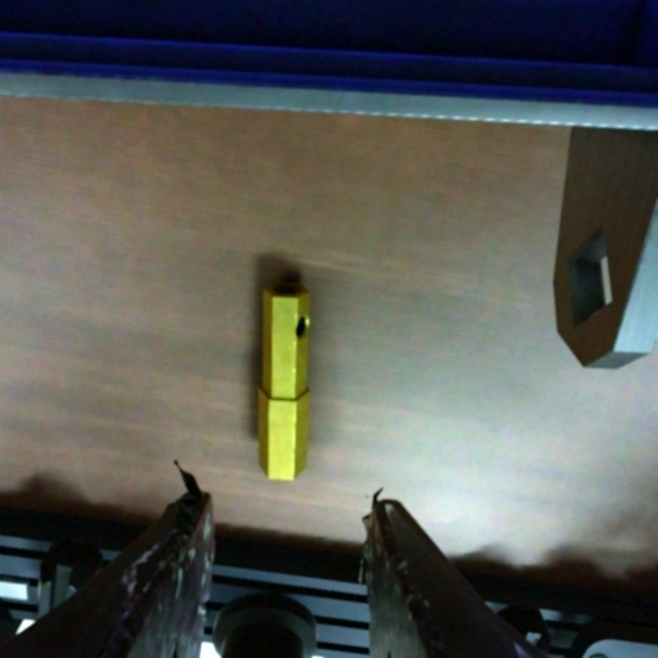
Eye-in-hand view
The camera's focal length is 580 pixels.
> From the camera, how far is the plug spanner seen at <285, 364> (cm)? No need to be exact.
23 cm or so.
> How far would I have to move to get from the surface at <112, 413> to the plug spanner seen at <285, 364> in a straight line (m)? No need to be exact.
Around 0.09 m, point to point.
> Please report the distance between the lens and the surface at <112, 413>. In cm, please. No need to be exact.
27 cm, roughly.
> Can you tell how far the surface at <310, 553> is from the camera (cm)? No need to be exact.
That's 30 cm.
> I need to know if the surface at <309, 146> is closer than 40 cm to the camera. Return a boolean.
True
